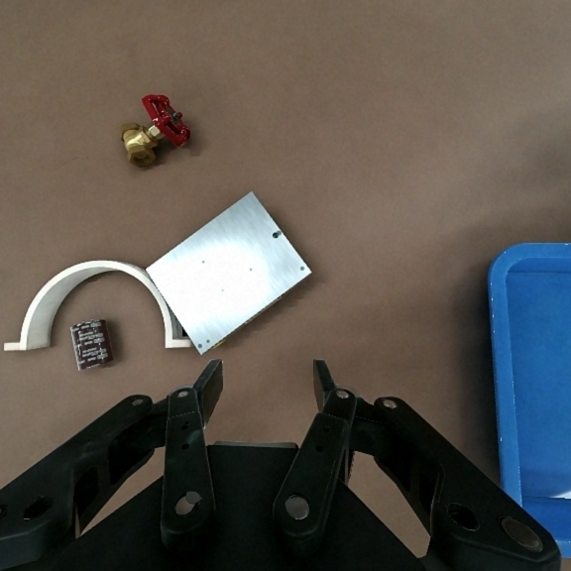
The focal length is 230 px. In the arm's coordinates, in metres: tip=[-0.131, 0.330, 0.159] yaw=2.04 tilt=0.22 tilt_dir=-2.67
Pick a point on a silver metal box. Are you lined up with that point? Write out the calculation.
Silver metal box: pixel (191, 277)
Where the gripper would land: (275, 347)
Offset right in the image ≈ -0.077 m
Offset up in the image ≈ 0.073 m
Image right, in the arm's axes = (cos(yaw), sin(yaw)) = (cos(2.04), sin(2.04)) = (-0.452, 0.892)
Image up, in the arm's axes = (-sin(yaw), cos(yaw)) = (-0.892, -0.452)
Move = offset right × image right + offset up × image up = -0.077 × (-0.452, 0.892) + 0.073 × (-0.892, -0.452) = (-0.030, -0.102) m
Goal = tip + move = (-0.131, 0.330) + (-0.030, -0.102) = (-0.161, 0.228) m
Distance to move = √((-0.030)² + (-0.102)²) = 0.106 m
Lined up (within 0.02 m)? 0.106 ≥ 0.02, so no
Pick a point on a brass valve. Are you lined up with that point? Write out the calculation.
Brass valve: pixel (143, 158)
Where the gripper would land: (275, 347)
Offset right in the image ≈ -0.152 m
Offset up in the image ≈ 0.220 m
Image right, in the arm's axes = (cos(yaw), sin(yaw)) = (cos(2.04), sin(2.04)) = (-0.452, 0.892)
Image up, in the arm's axes = (-sin(yaw), cos(yaw)) = (-0.892, -0.452)
Move = offset right × image right + offset up × image up = -0.152 × (-0.452, 0.892) + 0.220 × (-0.892, -0.452) = (-0.128, -0.235) m
Goal = tip + move = (-0.131, 0.330) + (-0.128, -0.235) = (-0.259, 0.095) m
Distance to move = √((-0.128)² + (-0.235)²) = 0.268 m
Lined up (within 0.02 m)? 0.268 ≥ 0.02, so no
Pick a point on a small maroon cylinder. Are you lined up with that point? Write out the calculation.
Small maroon cylinder: pixel (99, 342)
Where the gripper would land: (275, 347)
Offset right in the image ≈ -0.180 m
Offset up in the image ≈ 0.009 m
Image right, in the arm's axes = (cos(yaw), sin(yaw)) = (cos(2.04), sin(2.04)) = (-0.452, 0.892)
Image up, in the arm's axes = (-sin(yaw), cos(yaw)) = (-0.892, -0.452)
Move = offset right × image right + offset up × image up = -0.180 × (-0.452, 0.892) + 0.009 × (-0.892, -0.452) = (0.073, -0.165) m
Goal = tip + move = (-0.131, 0.330) + (0.073, -0.165) = (-0.058, 0.165) m
Distance to move = √(0.073² + (-0.165)²) = 0.180 m
Lined up (within 0.02 m)? 0.180 ≥ 0.02, so no
